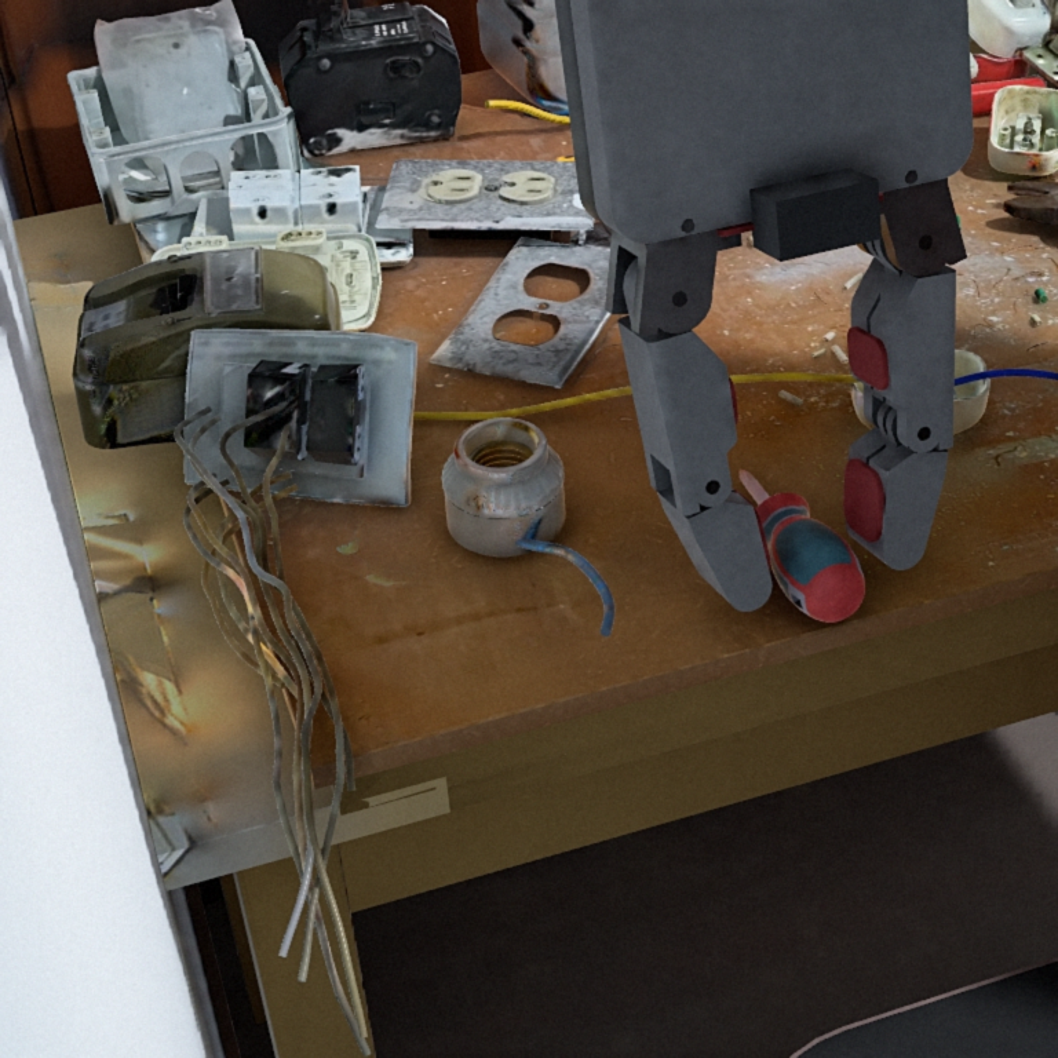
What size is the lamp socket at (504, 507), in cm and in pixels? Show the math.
Real size ≈ 6.0 cm
Endpoints: (499, 417), (507, 556)
Size in pixels = √((507 − 499)² + (556 − 417)²) = 139 px
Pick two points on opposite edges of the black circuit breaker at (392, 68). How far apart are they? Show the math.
Real size ≈ 9.9 cm
Endpoints: (284, 84), (458, 59)
Size in pixels = √((458 − 284)² + (84 − 59)²) = 176 px
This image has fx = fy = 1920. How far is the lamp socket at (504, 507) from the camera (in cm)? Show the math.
Distance = focal length × real size / size in pixels = 1920 × 6.0 / 139 = 82.9 cm
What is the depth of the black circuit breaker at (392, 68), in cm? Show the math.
Distance = focal length × real size / size in pixels = 1920 × 9.9 / 176 = 108.0 cm
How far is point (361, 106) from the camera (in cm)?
109.7
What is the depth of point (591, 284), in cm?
97.6
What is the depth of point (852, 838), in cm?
168.5
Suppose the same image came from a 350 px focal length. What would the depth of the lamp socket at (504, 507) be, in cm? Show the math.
Distance = focal length × real size / size in pixels = 350 × 6.0 / 139 = 15.1 cm
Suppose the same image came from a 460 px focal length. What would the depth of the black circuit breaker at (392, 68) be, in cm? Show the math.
Distance = focal length × real size / size in pixels = 460 × 9.9 / 176 = 25.9 cm
